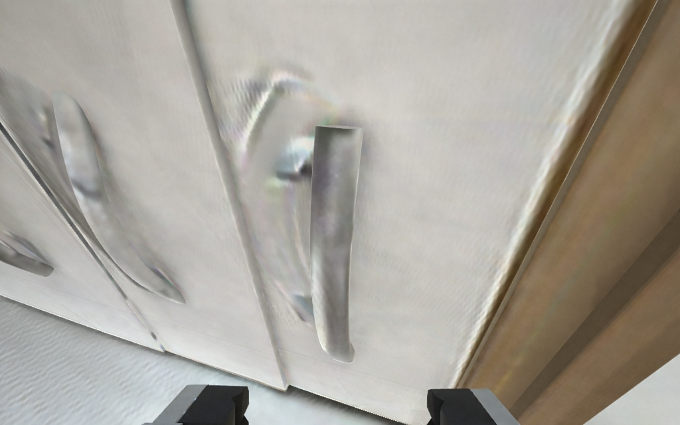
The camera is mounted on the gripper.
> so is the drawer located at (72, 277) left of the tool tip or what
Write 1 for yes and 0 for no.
1
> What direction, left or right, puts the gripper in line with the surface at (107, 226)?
Confirmed: left.
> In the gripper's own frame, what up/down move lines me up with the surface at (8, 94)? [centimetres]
Move the gripper 11.2 centimetres up.
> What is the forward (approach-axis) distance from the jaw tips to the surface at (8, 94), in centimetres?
Close to 7.8 centimetres.
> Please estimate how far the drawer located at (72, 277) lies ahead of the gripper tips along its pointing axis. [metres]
The drawer located at (72, 277) is 0.205 metres ahead.
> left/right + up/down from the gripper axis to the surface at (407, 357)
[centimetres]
It's 4.6 centimetres right and 4.5 centimetres down.
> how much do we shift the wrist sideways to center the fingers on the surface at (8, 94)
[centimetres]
Looks like 16.9 centimetres left.
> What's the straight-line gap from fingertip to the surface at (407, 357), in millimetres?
Estimated at 147 millimetres.
